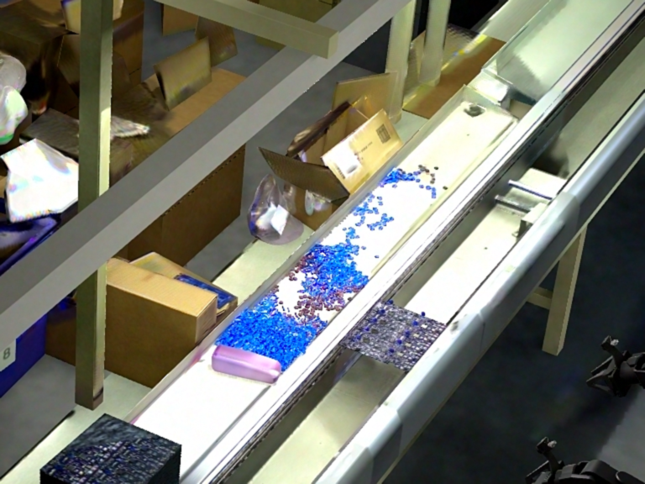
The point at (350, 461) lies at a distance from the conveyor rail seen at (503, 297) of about 0.78 metres.
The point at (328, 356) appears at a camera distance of 4.43 metres.
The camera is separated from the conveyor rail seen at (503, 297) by 4.71 metres.
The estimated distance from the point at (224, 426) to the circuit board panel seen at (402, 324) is 0.59 metres.
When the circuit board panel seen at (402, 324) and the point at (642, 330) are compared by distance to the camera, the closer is the circuit board panel seen at (402, 324).
